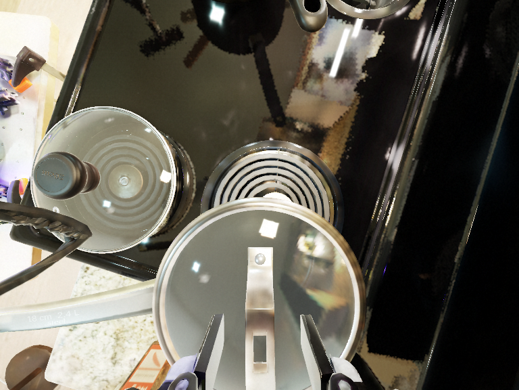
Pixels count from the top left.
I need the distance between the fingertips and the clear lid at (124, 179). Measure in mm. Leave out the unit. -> 227
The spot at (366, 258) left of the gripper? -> no
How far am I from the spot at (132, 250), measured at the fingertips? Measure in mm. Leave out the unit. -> 249
